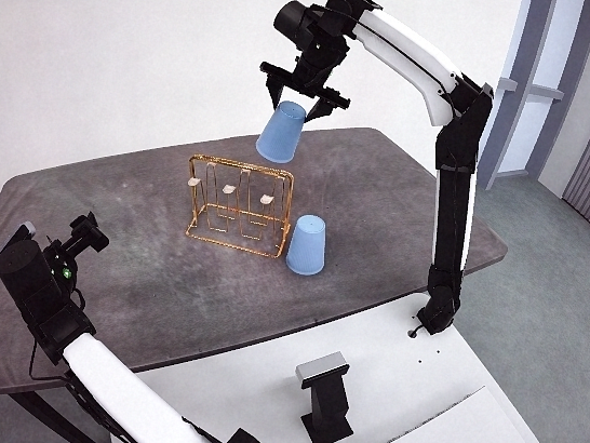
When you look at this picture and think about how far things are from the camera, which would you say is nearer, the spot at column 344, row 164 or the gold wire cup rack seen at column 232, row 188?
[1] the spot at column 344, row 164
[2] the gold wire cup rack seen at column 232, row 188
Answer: 2
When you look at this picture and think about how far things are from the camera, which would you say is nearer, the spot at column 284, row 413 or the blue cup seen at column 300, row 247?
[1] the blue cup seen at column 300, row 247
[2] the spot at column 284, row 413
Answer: 2
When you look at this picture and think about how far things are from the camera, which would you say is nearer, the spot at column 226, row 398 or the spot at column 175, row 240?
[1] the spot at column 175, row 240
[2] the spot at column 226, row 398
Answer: 2
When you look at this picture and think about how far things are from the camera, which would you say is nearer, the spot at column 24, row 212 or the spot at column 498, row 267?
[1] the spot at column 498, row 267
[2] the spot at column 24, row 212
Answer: 2
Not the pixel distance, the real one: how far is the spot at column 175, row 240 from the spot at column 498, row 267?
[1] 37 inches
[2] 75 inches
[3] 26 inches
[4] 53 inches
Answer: 2
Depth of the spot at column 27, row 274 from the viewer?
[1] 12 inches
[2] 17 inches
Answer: 1
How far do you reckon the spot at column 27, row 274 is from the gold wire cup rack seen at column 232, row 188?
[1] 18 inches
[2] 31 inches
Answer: 1
